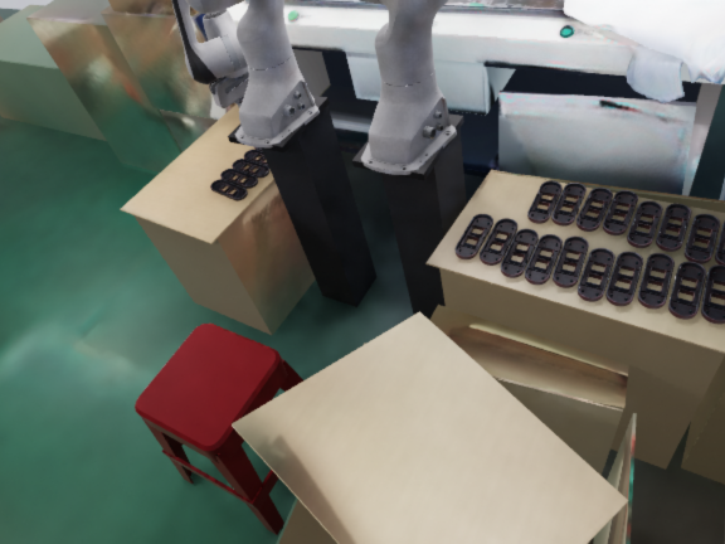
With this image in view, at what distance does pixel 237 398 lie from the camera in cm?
122.7

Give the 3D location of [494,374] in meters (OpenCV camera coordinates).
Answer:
(0.249, 0.194, 1.051)

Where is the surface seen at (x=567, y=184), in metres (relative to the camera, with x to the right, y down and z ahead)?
(0.465, -0.199, 1.260)

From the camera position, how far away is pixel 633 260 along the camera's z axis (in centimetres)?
109.7

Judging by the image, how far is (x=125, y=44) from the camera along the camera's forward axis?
6.522 ft

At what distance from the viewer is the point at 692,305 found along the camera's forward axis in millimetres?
1002

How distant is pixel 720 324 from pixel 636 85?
1.736ft

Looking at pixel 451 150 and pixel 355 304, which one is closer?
pixel 451 150

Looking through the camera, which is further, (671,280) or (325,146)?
(325,146)

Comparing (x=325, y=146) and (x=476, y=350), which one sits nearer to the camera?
(x=476, y=350)

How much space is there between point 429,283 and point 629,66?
69.8 centimetres

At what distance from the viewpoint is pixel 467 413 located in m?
0.962

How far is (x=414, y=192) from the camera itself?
1.274m

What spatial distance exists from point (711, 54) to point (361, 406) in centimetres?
95.0

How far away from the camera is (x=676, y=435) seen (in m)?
1.200

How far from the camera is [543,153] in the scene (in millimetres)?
1506

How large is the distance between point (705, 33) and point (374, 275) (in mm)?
1127
